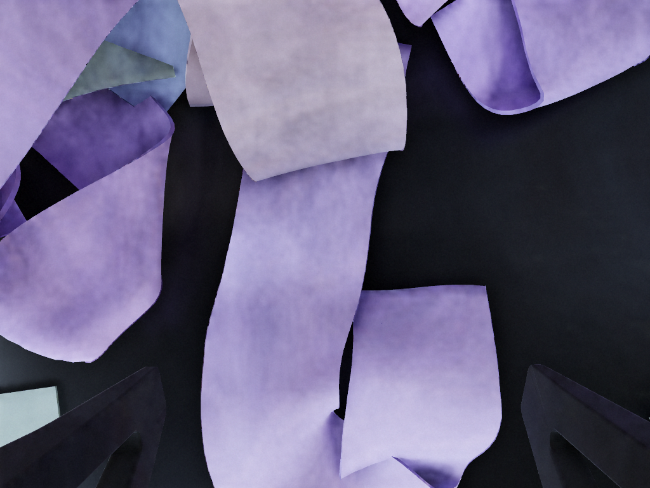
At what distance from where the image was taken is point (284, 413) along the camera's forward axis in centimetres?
12.7

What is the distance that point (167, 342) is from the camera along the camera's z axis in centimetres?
16.2

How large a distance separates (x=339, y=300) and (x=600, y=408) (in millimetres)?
72

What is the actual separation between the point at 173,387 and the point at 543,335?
0.126 m

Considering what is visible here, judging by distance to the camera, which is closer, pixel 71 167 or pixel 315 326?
pixel 315 326

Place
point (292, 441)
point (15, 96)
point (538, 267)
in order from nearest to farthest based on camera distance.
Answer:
point (15, 96)
point (292, 441)
point (538, 267)

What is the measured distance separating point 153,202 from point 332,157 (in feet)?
0.175

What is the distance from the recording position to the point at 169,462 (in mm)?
161

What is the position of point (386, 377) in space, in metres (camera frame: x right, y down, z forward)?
(0.017, 0.037, 0.133)

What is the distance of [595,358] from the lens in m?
0.160

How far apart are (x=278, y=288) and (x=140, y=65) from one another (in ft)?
0.254

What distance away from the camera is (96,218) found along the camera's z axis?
0.416 feet

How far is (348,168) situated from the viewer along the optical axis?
141 millimetres

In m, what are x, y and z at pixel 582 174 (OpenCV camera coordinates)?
(0.087, -0.023, 0.161)

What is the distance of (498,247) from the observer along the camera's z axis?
0.528 ft

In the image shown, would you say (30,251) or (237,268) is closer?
(30,251)

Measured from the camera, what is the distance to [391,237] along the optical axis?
0.162m
